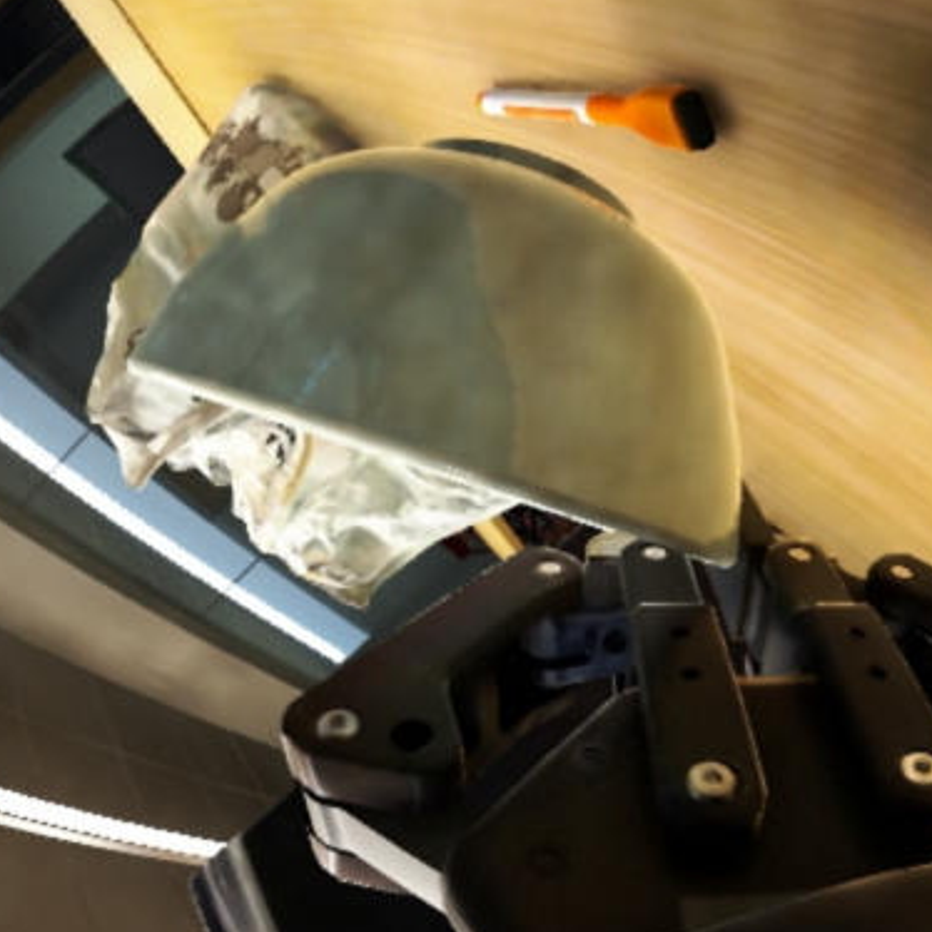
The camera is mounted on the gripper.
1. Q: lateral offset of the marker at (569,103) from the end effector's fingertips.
Left: 26 millimetres.
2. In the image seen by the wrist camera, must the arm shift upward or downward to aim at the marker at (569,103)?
Up.
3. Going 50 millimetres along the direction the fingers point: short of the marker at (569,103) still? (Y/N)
Y.
